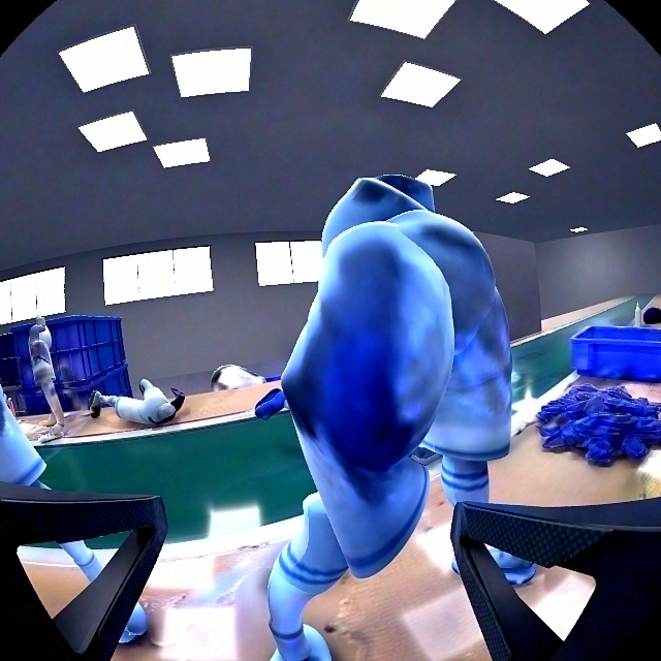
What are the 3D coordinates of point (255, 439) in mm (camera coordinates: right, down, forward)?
(-156, 227, 576)

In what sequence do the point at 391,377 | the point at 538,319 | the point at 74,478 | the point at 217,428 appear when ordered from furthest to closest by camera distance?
1. the point at 538,319
2. the point at 217,428
3. the point at 74,478
4. the point at 391,377

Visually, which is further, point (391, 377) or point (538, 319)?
point (538, 319)

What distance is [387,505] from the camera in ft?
0.28

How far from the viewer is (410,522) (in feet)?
0.28

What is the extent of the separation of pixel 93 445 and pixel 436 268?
794mm

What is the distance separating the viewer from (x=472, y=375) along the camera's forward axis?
0.14 metres

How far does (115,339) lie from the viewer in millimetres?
1244

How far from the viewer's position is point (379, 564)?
83mm

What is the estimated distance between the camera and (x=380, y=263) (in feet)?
0.32

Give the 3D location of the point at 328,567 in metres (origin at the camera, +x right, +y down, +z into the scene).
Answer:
(-0.001, 0.107, 0.104)

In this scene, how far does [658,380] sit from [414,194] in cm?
82.1

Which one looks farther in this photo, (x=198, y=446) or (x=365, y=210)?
(x=198, y=446)

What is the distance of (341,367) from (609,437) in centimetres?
45.5

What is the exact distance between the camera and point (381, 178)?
0.13 metres

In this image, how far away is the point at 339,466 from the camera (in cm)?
8.6

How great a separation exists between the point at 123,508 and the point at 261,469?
0.44 metres
